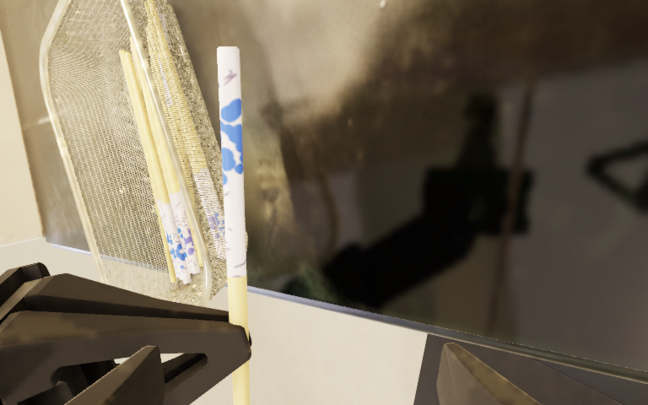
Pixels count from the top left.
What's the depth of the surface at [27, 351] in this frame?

5.5 inches

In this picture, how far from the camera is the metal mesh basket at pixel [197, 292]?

15.5 inches

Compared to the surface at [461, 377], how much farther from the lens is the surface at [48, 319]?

2.3 inches

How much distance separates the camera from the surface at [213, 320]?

6.8 inches

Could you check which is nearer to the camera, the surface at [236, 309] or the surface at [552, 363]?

the surface at [236, 309]

